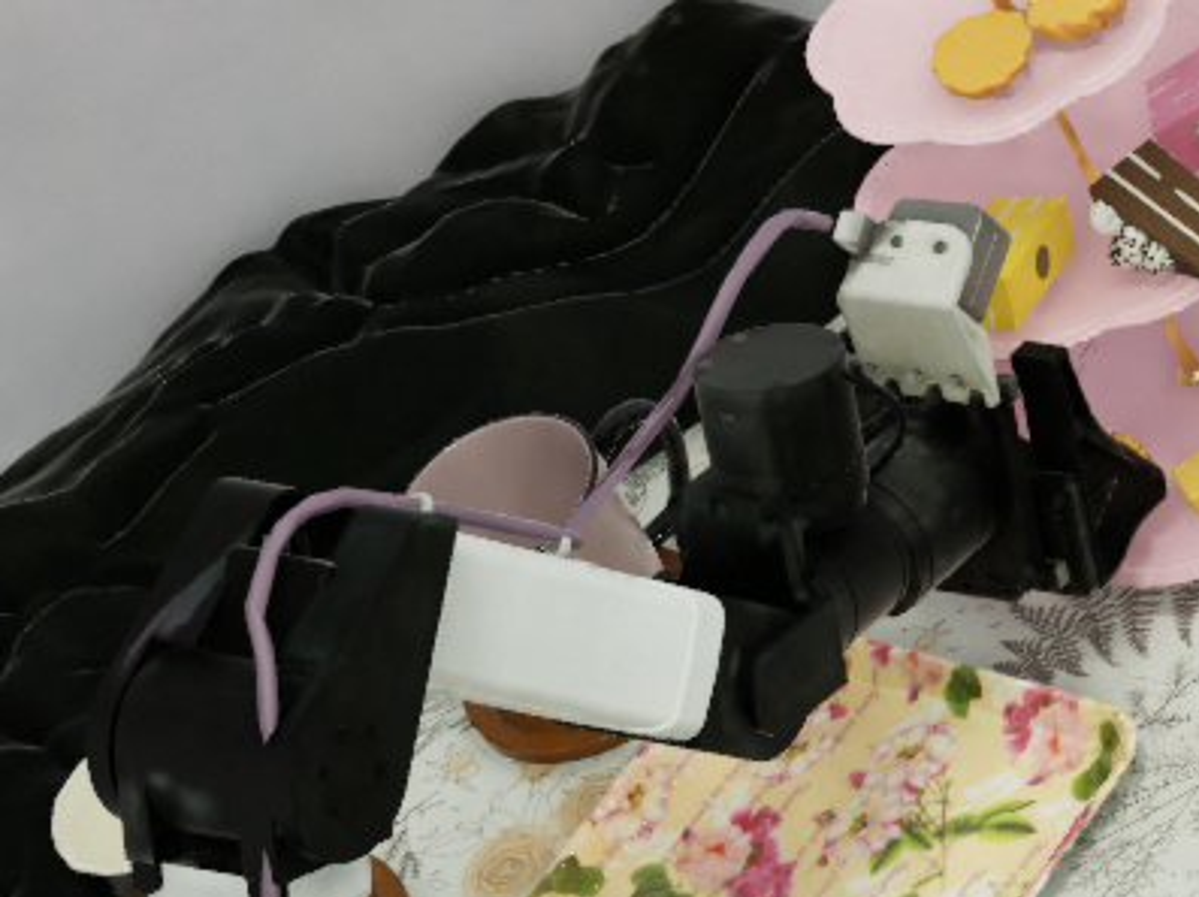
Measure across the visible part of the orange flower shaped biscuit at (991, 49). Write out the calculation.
True size ≈ 4.0 cm
Edges: (936, 77), (1031, 30)
Size in the image = √((1031 − 936)² + (77 − 30)²) = 106 px
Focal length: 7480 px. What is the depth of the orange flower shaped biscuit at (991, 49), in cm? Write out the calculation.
Depth = focal length × true size ÷ size in the image = 7480 × 4.0 ÷ 106 = 282.3 cm
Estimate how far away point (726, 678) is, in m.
2.69
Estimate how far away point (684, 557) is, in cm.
275.5
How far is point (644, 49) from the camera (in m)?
3.15
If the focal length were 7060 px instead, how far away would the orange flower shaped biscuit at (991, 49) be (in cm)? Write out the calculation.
Depth = focal length × true size ÷ size in the image = 7060 × 4.0 ÷ 106 = 266.4 cm
